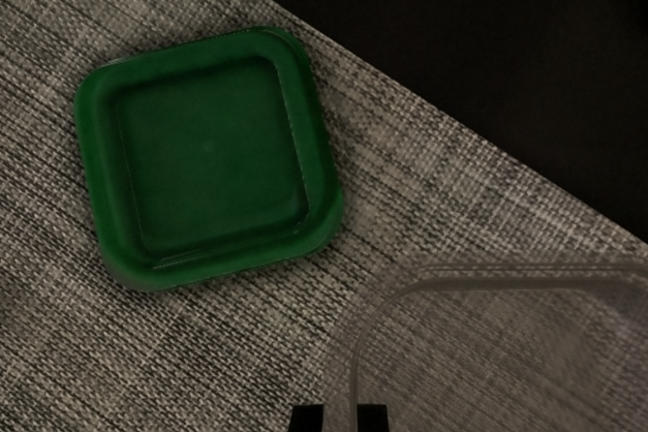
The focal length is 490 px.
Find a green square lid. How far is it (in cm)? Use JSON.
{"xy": [154, 155], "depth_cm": 18.0}
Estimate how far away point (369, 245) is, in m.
0.18
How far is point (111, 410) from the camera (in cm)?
17.4
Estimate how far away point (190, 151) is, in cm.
18.0
